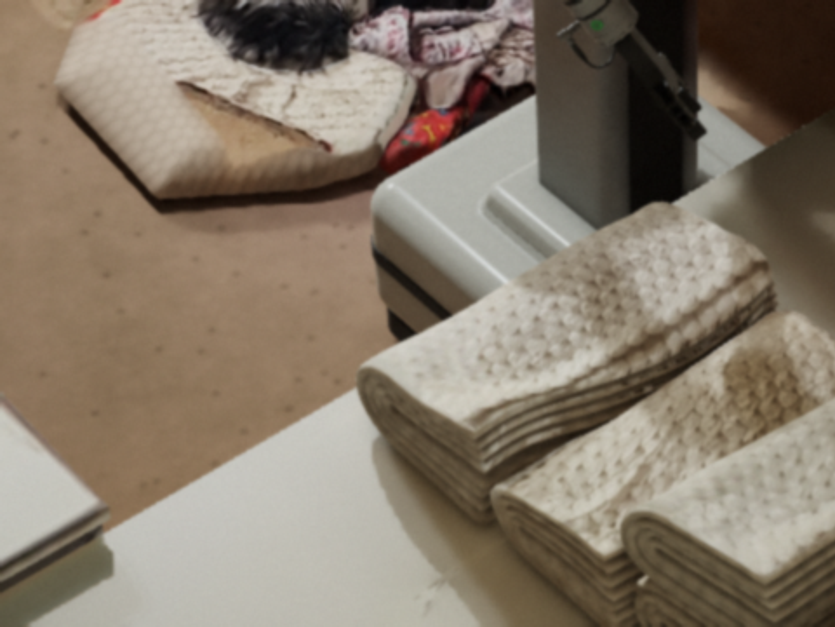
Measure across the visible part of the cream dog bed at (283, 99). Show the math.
True size ~ 54.3 cm
Opposite edges: (66, 99), (419, 99)
Apparent size = 419 - 66 = 353 px
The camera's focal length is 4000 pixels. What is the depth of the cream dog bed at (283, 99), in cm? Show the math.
Depth = focal length * true size / apparent size = 4000 * 54.3 / 353 = 615.3 cm
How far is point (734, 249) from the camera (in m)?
4.460
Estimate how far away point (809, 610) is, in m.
4.035
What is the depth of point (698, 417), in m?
4.288
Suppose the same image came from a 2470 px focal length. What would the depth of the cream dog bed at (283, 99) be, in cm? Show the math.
Depth = focal length * true size / apparent size = 2470 * 54.3 / 353 = 379.9 cm
